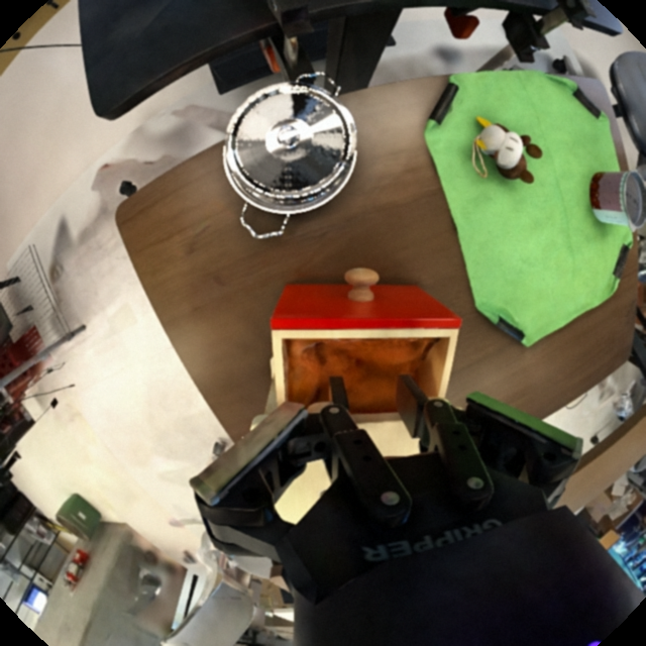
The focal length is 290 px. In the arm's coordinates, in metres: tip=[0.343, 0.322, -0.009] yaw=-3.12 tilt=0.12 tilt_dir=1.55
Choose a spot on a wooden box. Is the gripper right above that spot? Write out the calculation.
Wooden box: pixel (347, 303)
Spot straight below the gripper: (360, 361)
Gap right in the image ≈ -0.010 m
Gap up in the image ≈ 0.040 m
Image right, in the arm's axes = (cos(yaw), sin(yaw)) = (cos(-3.12), sin(-3.12)) = (-1.000, -0.022)
Image up, in the arm's axes = (-sin(yaw), cos(yaw)) = (0.022, -1.000)
Move = gap right * image right + gap up * image up = -0.010 * (-1.000, -0.022) + 0.040 * (0.022, -1.000) = (0.011, -0.040) m
New position = tip + move = (0.343, 0.322) + (0.011, -0.040) = (0.354, 0.282) m
Distance to move = sqrt(0.011^2 + (-0.040)^2) = 0.041 m
Lined up (within 0.02 m)? 0.041 >= 0.02, so no
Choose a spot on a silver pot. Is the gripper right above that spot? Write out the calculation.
Silver pot: pixel (296, 207)
Spot straight below the gripper: (360, 361)
Gap right in the image ≈ -0.045 m
Gap up in the image ≈ 0.104 m
Image right, in the arm's axes = (cos(yaw), sin(yaw)) = (cos(-3.12), sin(-3.12)) = (-1.000, -0.022)
Image up, in the arm's axes = (-sin(yaw), cos(yaw)) = (0.022, -1.000)
Move = gap right * image right + gap up * image up = -0.045 * (-1.000, -0.022) + 0.104 * (0.022, -1.000) = (0.047, -0.103) m
New position = tip + move = (0.343, 0.322) + (0.047, -0.103) = (0.390, 0.219) m
Distance to move = sqrt(0.047^2 + (-0.103)^2) = 0.113 m
Lined up (within 0.02 m)? 0.113 >= 0.02, so no
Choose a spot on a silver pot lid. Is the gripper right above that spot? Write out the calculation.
Silver pot lid: pixel (277, 132)
Spot straight below the gripper: (360, 361)
Gap right in the image ≈ -0.058 m
Gap up in the image ≈ 0.159 m
Image right, in the arm's axes = (cos(yaw), sin(yaw)) = (cos(-3.12), sin(-3.12)) = (-1.000, -0.022)
Image up, in the arm's axes = (-sin(yaw), cos(yaw)) = (0.022, -1.000)
Move = gap right * image right + gap up * image up = -0.058 * (-1.000, -0.022) + 0.159 * (0.022, -1.000) = (0.061, -0.158) m
New position = tip + move = (0.343, 0.322) + (0.061, -0.158) = (0.404, 0.164) m
Distance to move = sqrt(0.061^2 + (-0.158)^2) = 0.169 m
Lined up (within 0.02 m)? 0.169 >= 0.02, so no
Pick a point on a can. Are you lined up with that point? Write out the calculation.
Can: pixel (609, 190)
Spot straight below the gripper: (360, 361)
Gap right in the image ≈ 0.287 m
Gap up in the image ≈ 0.167 m
Image right, in the arm's axes = (cos(yaw), sin(yaw)) = (cos(-3.12), sin(-3.12)) = (-1.000, -0.022)
Image up, in the arm's axes = (-sin(yaw), cos(yaw)) = (0.022, -1.000)
Move = gap right * image right + gap up * image up = 0.287 * (-1.000, -0.022) + 0.167 * (0.022, -1.000) = (-0.283, -0.173) m
New position = tip + move = (0.343, 0.322) + (-0.283, -0.173) = (0.060, 0.149) m
Distance to move = sqrt((-0.283)^2 + (-0.173)^2) = 0.332 m
Lined up (within 0.02 m)? 0.332 >= 0.02, so no
